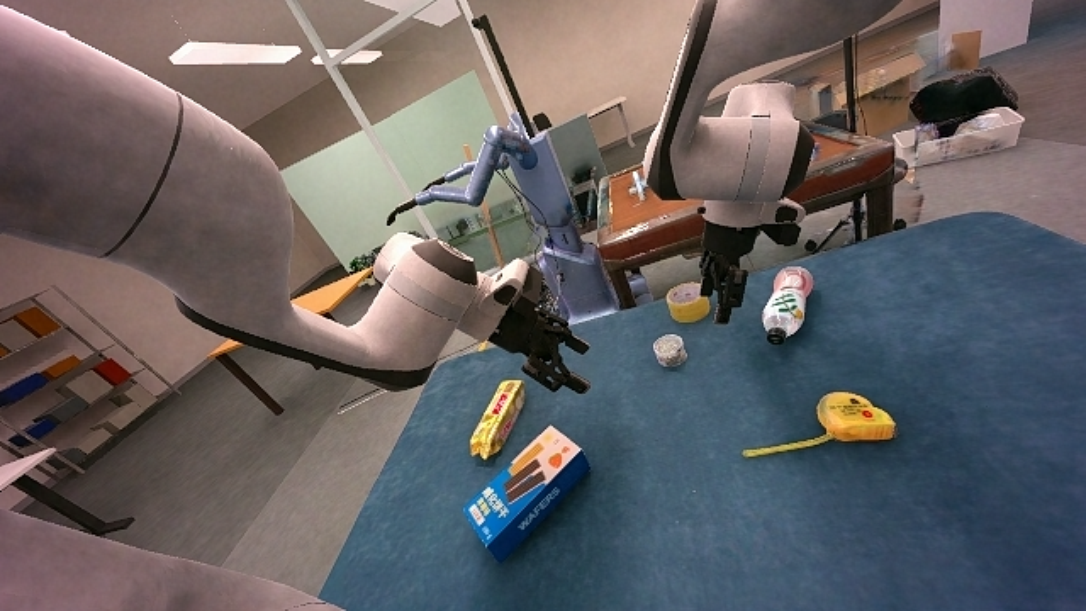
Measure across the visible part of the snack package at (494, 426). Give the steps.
Physical size ~ 19.1 cm
Opposite edges: (480, 456), (518, 380)
Apparent size = sqrt((518 - 480)**2 + (456 - 380)**2) = 85 px
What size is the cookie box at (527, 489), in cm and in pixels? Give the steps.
Physical size ~ 21.2 cm
Opposite edges: (480, 537), (575, 443)
Apparent size = sqrt((575 - 480)**2 + (537 - 443)**2) = 134 px
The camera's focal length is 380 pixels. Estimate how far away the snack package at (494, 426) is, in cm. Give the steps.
Distance from the camera = focal length * physical size / apparent size = 380 * 19.1 / 85 = 85.4 cm
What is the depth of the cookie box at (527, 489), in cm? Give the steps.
Distance from the camera = focal length * physical size / apparent size = 380 * 21.2 / 134 = 60.1 cm
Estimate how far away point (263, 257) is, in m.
0.26
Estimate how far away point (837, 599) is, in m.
0.42
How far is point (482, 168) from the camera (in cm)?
150.9
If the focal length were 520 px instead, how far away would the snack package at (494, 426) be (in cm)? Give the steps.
Distance from the camera = focal length * physical size / apparent size = 520 * 19.1 / 85 = 116.8 cm
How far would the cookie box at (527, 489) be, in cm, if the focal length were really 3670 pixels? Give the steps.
Distance from the camera = focal length * physical size / apparent size = 3670 * 21.2 / 134 = 580.6 cm
